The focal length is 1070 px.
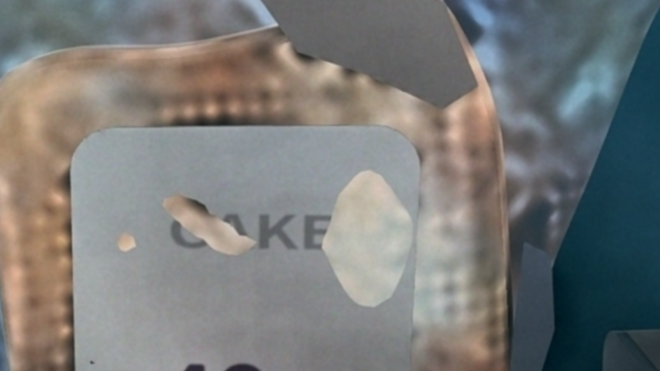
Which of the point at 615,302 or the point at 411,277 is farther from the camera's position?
the point at 615,302

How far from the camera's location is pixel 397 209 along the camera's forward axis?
142 millimetres

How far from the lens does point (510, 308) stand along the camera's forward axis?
150 mm

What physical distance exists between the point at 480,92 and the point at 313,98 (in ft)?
0.074

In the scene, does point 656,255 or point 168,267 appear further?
point 656,255

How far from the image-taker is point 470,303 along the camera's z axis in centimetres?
14.6

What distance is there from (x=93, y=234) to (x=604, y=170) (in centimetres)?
7.8

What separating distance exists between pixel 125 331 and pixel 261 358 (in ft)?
0.062

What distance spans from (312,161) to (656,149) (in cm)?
5.8

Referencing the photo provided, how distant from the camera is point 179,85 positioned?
13.8cm

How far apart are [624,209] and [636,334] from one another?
0.032m

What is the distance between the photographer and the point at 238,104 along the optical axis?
13.8 centimetres

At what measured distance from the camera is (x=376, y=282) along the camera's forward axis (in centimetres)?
14.4

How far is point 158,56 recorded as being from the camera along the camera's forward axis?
0.461 ft

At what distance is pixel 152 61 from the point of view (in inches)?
5.50

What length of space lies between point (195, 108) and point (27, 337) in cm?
4.0

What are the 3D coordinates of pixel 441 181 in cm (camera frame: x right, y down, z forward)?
(1.5, 0.0, 14.1)

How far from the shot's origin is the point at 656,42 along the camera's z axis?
161 mm

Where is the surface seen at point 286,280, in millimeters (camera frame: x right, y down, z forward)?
(-6, 13, 144)

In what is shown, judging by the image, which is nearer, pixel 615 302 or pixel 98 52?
pixel 98 52

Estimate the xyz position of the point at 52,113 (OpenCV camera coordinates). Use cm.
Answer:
(-3.6, -0.9, 13.8)
